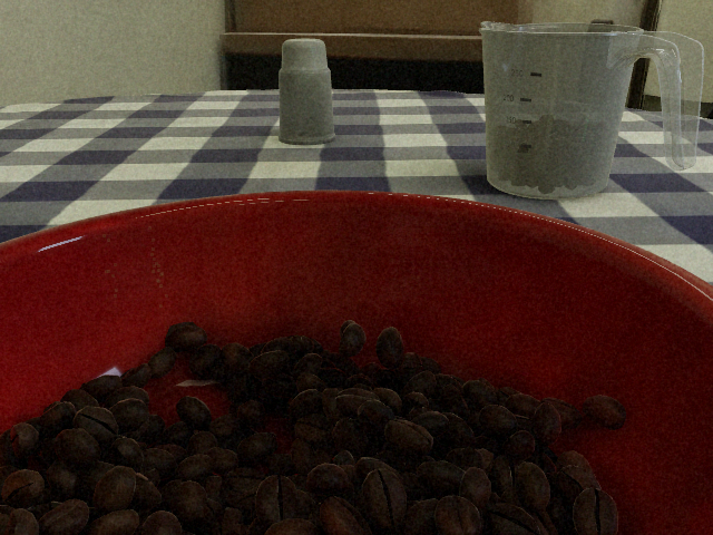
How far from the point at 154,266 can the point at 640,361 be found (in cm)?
11.9

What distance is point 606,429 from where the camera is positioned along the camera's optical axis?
0.489 feet

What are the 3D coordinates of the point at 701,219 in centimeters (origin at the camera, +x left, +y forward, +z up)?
(-16.9, 34.8, 2.4)

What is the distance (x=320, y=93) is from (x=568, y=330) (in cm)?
36.9

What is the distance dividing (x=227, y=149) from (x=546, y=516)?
1.328ft

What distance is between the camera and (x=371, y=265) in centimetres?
19.6

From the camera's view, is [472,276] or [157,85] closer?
[472,276]

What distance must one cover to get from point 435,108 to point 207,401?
1.647 ft

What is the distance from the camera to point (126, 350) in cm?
18.0

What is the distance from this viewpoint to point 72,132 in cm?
55.9

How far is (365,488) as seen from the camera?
0.126m

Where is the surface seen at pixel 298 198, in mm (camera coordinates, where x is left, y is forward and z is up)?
(16, 195, 19)

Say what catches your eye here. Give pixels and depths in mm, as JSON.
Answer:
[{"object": "stepped cylinder", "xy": [302, 89], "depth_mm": 494}, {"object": "translucent container", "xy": [539, 112], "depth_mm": 357}]

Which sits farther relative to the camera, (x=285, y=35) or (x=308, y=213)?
(x=285, y=35)

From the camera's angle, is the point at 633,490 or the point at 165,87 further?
the point at 165,87

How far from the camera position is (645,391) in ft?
0.463

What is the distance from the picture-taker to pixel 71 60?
100.7 cm

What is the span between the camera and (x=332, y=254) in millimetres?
197
